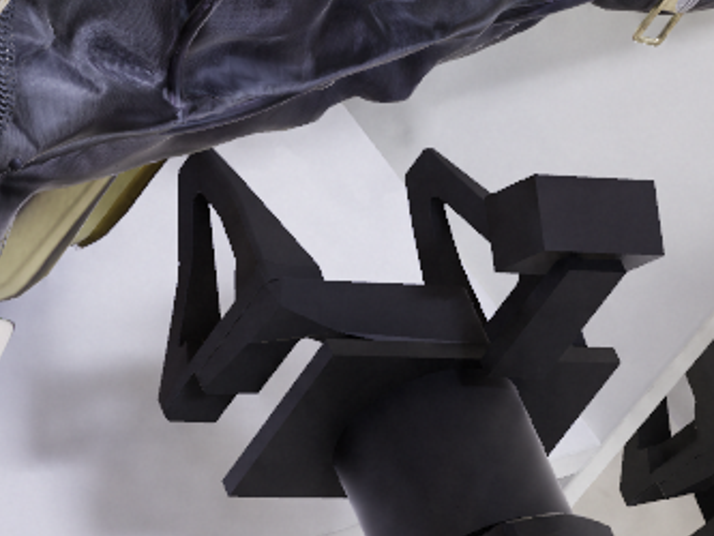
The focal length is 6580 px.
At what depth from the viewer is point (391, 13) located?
5.267 feet

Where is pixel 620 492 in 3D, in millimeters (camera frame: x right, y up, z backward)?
(91, -78, -2276)

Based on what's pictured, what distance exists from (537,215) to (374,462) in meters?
0.10

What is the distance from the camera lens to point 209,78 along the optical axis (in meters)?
1.58

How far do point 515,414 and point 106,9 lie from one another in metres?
0.36

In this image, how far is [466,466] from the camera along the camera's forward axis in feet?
6.08

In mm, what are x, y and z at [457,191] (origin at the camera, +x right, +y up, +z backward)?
(30, 23, -1950)

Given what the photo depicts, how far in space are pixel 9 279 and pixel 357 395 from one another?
7.39 inches

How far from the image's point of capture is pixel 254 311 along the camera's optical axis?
6.096ft

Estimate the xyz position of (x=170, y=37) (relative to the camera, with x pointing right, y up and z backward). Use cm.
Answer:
(-4.4, 5.4, -155.1)

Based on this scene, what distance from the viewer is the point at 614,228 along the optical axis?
1832mm

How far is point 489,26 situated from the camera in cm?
165.0

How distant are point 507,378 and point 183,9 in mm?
357

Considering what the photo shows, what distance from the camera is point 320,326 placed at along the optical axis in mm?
1857

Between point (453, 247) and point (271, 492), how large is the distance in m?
0.11

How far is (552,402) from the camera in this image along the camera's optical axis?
75.05 inches

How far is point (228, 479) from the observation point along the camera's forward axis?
188.4cm
